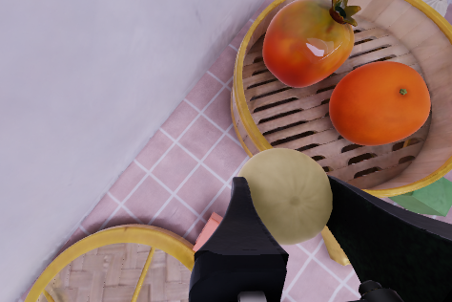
Operator: how far the orange fruit at (383, 104) from gripper fingers
(A) 17.4cm
(B) 11.8cm
Robot: (B)
Operator: Project the fingertip-to-glossy round fruit at (303, 41) vector onto the approach axis: how long is it?
(A) 7.5cm
(B) 4.1cm
(C) 2.2cm
Robot: (A)
Operator: The glossy round fruit at (303, 41): lateral and vertical shift needed to align the TCP?
(A) right by 3.4cm; down by 8.4cm
(B) left by 3.4cm; up by 8.4cm
(C) right by 3.4cm; up by 8.4cm
(D) left by 3.4cm; down by 8.4cm
Robot: (C)
